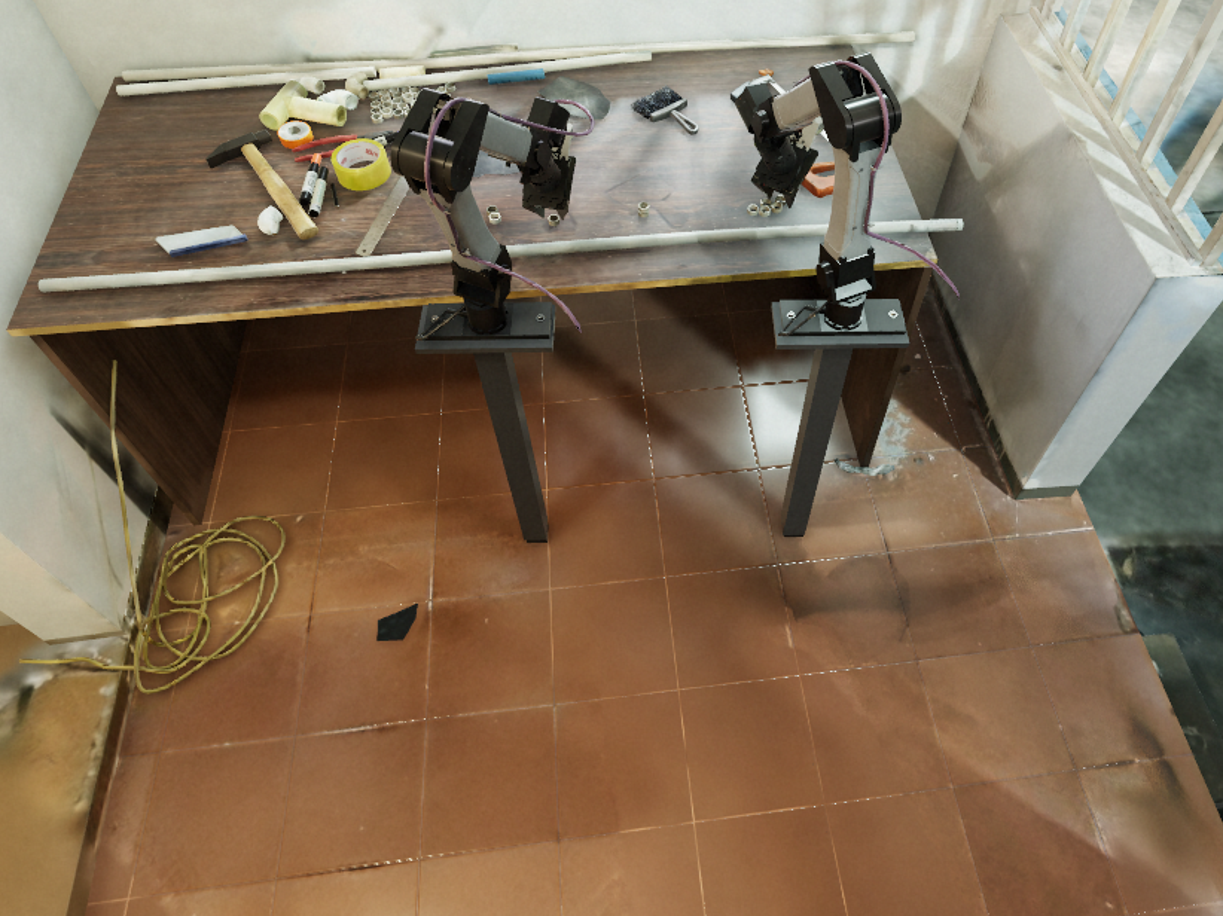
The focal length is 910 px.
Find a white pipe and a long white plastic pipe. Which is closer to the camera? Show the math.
White pipe: at (848, 40), depth ≈ 207.3 cm
Long white plastic pipe: at (274, 269), depth ≈ 158.9 cm
Depths: 158.9 < 207.3
Closer to the camera: long white plastic pipe
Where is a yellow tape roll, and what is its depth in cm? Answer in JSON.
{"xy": [371, 171], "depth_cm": 172.2}
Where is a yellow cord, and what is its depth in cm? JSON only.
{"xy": [203, 571], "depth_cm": 202.6}
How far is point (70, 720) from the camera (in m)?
1.784
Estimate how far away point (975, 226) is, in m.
2.320
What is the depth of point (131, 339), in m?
1.874
